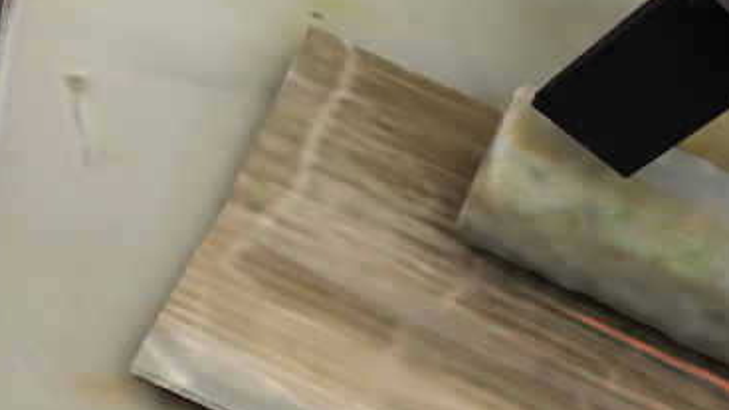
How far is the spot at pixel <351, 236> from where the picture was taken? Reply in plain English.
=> The range from the camera to the spot at pixel <351, 236> is 0.479 metres.
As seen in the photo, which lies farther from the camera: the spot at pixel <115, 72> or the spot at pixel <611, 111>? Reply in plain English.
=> Of the spot at pixel <115, 72> and the spot at pixel <611, 111>, the one with the larger depth is the spot at pixel <115, 72>.
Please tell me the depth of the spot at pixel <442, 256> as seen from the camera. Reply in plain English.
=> Relative to the camera, the spot at pixel <442, 256> sits at a depth of 0.482 metres.
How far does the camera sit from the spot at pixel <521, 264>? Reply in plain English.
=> The z-distance from the camera to the spot at pixel <521, 264> is 0.477 metres.
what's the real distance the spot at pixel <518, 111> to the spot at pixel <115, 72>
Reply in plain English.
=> The 3D distance between the spot at pixel <518, 111> and the spot at pixel <115, 72> comes to 0.119 metres.
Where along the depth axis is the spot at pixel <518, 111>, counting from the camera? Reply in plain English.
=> The spot at pixel <518, 111> has a depth from the camera of 0.463 metres.
